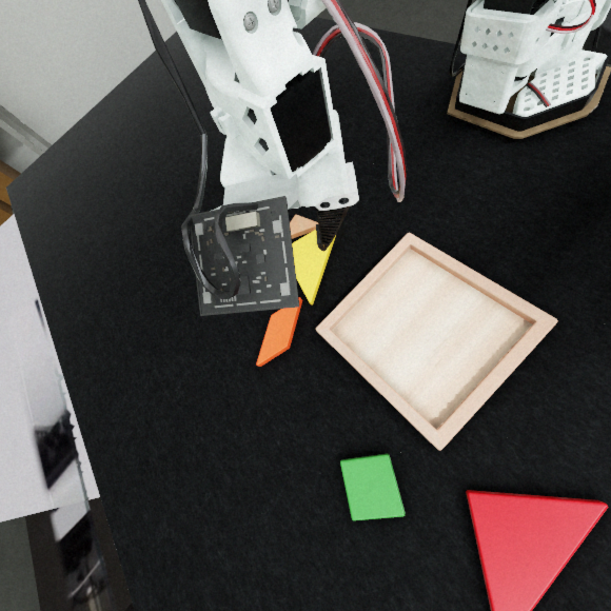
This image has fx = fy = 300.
What's the z-distance of point (430, 32) from the camera, in mm? Format: JSON
=> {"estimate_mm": 1384}
Judging from the image, how far is point (72, 227) from the wooden tray at (434, 304), in mm? Format: JSON
=> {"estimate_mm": 533}
Between point (107, 417) and point (537, 532), how far is it, in mm? Format: JSON
=> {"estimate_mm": 358}
Looking at this photo, what's the depth of point (274, 120), in mm? Format: JSON
=> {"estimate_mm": 105}
